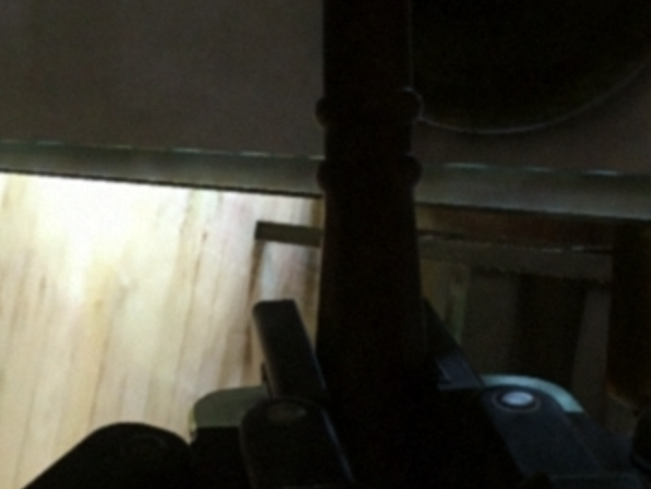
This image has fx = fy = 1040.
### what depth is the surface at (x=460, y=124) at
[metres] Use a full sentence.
Seen from the camera, the surface at (x=460, y=124) lies at a depth of 0.197 m.

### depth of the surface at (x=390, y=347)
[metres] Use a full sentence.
Along the camera's viewing axis, the surface at (x=390, y=347) is 0.146 m out.

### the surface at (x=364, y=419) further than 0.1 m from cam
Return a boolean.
True

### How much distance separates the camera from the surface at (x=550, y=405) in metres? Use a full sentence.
The camera depth at the surface at (x=550, y=405) is 0.140 m.

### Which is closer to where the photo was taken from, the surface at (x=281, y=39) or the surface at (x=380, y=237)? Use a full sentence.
The nearer to the camera, of the surface at (x=281, y=39) and the surface at (x=380, y=237), is the surface at (x=380, y=237).

